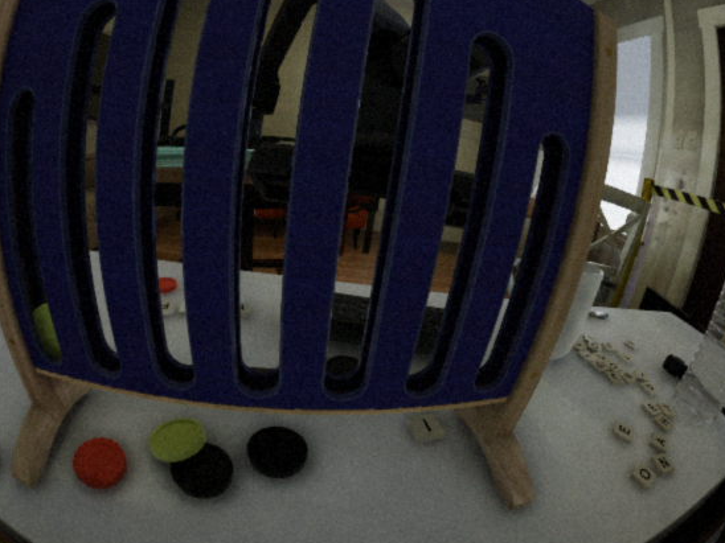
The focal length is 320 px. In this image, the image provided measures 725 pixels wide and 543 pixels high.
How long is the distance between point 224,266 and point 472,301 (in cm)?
9.2

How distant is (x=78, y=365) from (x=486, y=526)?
0.208 m

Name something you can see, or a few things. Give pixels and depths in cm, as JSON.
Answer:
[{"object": "black disc", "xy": [212, 461], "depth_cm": 13.1}, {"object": "red disc", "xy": [97, 467], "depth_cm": 10.1}, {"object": "letter tile", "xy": [426, 426], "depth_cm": 18.3}, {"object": "yellow-green chip", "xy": [179, 440], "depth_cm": 13.0}, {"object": "clear water bottle", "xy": [695, 395], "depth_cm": 17.1}, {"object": "blue game board", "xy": [39, 226], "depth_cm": 7.7}]

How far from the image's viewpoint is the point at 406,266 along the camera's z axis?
110 mm

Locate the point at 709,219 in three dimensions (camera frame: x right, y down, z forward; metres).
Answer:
(1.753, -0.249, 0.930)

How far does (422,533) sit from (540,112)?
18.8cm

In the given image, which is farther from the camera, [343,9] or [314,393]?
[314,393]

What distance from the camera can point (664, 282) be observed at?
1239 mm

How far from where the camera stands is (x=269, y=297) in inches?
12.80

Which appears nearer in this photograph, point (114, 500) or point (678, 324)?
point (114, 500)

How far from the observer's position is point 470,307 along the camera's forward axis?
0.397ft

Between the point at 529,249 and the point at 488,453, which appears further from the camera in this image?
the point at 488,453

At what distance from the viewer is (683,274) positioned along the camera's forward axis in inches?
43.15

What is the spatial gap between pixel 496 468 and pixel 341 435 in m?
0.092

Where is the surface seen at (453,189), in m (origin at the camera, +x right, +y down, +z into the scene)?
(0.065, -0.059, 0.220)

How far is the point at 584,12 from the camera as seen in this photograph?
0.273 ft

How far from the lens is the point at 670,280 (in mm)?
1200

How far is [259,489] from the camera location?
12.8 cm
